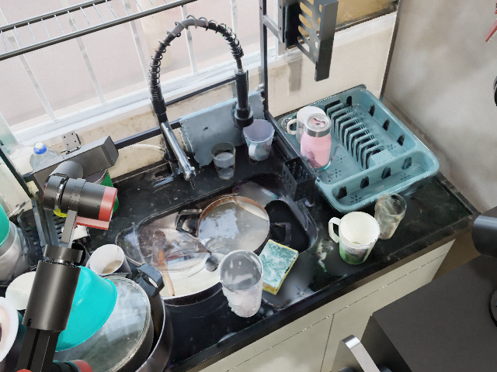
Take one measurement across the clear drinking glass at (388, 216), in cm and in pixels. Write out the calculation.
Real size: about 6.0 cm
Opposite edges: (375, 211), (400, 220)
Size in the image = sqrt((400 - 375)^2 + (220 - 211)^2) = 27 px
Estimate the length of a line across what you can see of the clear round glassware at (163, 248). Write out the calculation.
Real size: about 22.6 cm
Opposite edges: (116, 236), (204, 259)
Size in the image = sqrt((204 - 116)^2 + (259 - 236)^2) = 91 px
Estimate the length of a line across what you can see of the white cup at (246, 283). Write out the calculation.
Real size: about 8.3 cm
Opposite edges: (221, 283), (262, 283)
Size in the image = 262 - 221 = 41 px
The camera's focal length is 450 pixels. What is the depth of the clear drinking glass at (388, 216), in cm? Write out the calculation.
Depth = focal length * real size / size in the image = 450 * 6.0 / 27 = 100.0 cm
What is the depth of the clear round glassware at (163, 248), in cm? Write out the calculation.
Depth = focal length * real size / size in the image = 450 * 22.6 / 91 = 111.8 cm
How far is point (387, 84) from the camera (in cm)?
144.6
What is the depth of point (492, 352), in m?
0.483
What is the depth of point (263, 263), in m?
1.089
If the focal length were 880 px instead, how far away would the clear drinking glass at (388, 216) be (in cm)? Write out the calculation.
Depth = focal length * real size / size in the image = 880 * 6.0 / 27 = 195.6 cm
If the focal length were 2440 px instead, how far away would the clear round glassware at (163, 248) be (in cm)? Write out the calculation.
Depth = focal length * real size / size in the image = 2440 * 22.6 / 91 = 606.0 cm
